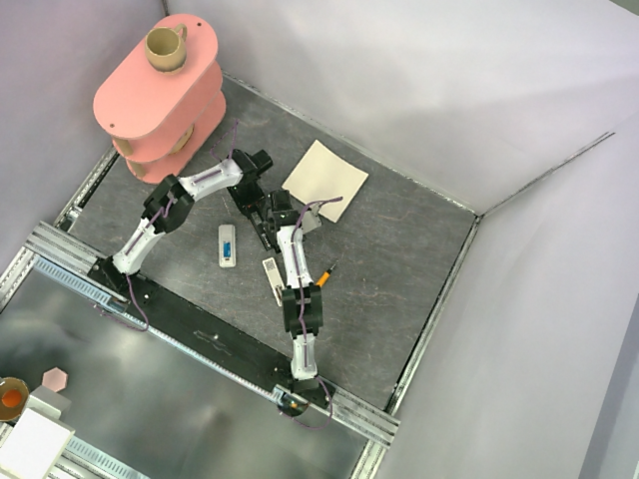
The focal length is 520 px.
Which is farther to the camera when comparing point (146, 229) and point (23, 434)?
point (146, 229)

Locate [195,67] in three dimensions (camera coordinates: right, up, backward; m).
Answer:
(-0.324, 0.449, -1.365)

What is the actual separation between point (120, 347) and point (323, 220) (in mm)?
723

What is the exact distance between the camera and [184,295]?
1.583 m

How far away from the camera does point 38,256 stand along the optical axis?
1.560 m

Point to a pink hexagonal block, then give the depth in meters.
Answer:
(59, 381), 1.472 meters

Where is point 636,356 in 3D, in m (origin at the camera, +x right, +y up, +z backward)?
(0.487, -0.180, -0.805)

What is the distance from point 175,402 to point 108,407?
18.5 centimetres

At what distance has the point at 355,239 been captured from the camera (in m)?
1.685

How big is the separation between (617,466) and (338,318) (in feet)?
3.158

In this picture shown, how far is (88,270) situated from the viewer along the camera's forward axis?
61.70 inches

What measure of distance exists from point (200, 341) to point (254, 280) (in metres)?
0.241

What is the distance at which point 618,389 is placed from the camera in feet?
2.644

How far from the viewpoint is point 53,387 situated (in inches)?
57.73

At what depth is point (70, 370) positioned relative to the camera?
1495 mm

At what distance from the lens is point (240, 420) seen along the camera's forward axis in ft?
4.970

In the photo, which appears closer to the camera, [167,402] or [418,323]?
[167,402]

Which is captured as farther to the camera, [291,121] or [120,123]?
[291,121]

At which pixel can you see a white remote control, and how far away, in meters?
(279, 283), 1.603 meters
